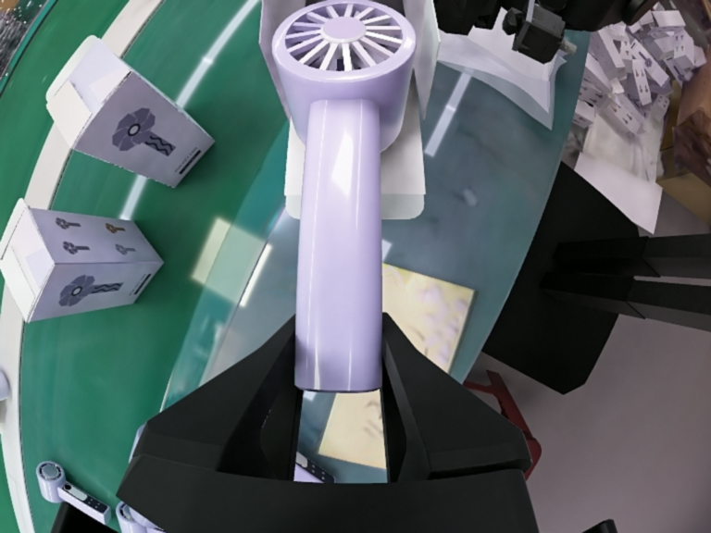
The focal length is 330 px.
Is the lavender fan at x=322, y=83 out past 20 cm from the camera? (Y/N)

N

Checking: how far is the white carton at x=102, y=92 from my camera right now? No need to be exact.

17 cm

Is the spot at x=68, y=204 further back in the scene than the spot at x=549, y=463? (Y/N)

N

Is the spot at x=81, y=142 nearer to the camera than the spot at x=516, y=176, or the other way round?

the spot at x=81, y=142

What is the depth value of the spot at x=368, y=181? No need to be exact.

10 cm

